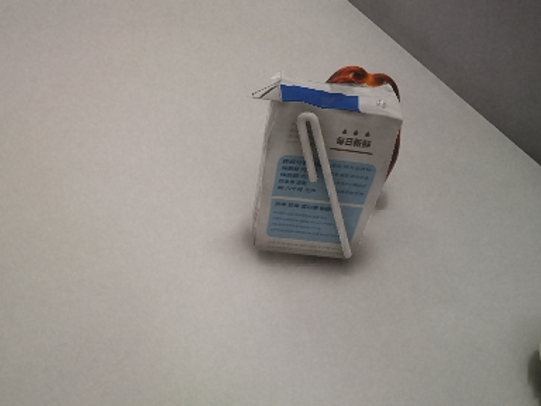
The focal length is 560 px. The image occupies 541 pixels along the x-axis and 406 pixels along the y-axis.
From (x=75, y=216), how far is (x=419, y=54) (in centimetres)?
37.1

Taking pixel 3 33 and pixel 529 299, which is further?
pixel 3 33

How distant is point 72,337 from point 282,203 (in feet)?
0.434

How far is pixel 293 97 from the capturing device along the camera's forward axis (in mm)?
272

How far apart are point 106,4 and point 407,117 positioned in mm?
315

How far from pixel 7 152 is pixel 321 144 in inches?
8.85

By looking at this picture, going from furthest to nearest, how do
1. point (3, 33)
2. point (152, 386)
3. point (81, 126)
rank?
point (3, 33) > point (81, 126) > point (152, 386)

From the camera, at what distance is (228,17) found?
56.2 cm

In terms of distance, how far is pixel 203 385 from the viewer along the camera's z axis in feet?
0.898

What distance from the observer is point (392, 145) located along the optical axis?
0.285 metres

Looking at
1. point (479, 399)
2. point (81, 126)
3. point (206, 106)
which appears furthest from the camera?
point (206, 106)

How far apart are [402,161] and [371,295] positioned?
136mm

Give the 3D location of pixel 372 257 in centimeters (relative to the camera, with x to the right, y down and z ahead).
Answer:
(6.4, 3.4, 35.2)

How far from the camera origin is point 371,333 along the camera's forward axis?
311mm

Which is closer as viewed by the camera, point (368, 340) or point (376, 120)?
point (376, 120)

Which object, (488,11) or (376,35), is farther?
(376,35)

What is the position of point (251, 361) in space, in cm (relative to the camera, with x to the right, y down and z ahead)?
(-1.0, 8.2, 28.7)

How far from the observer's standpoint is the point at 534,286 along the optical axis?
35.4cm

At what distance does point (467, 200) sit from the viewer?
0.405 m

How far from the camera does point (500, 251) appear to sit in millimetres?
372

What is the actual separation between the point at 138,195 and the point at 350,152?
0.147 m

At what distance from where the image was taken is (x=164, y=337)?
29.0 cm

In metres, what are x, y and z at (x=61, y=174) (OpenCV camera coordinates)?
(-0.140, -0.019, 0.366)
